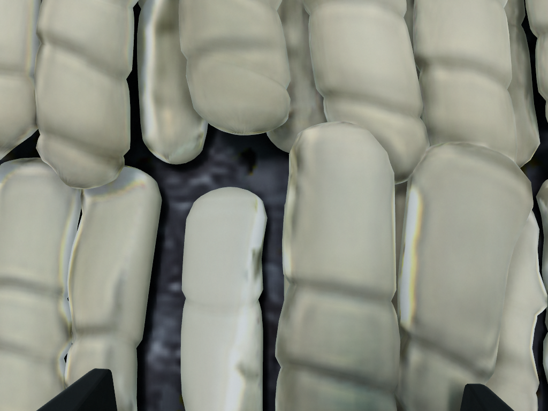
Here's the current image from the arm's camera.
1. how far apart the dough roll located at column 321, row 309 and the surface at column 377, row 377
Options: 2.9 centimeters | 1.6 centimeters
1.6 centimeters
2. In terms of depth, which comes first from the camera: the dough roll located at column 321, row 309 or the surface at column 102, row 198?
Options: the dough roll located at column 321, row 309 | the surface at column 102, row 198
the dough roll located at column 321, row 309
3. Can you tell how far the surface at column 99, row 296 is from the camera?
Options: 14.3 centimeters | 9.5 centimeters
14.3 centimeters
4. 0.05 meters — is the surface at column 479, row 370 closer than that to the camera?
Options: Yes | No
No
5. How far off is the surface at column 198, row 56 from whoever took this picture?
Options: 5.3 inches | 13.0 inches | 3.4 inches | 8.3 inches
5.3 inches
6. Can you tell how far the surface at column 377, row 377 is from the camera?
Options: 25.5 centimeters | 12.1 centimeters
12.1 centimeters
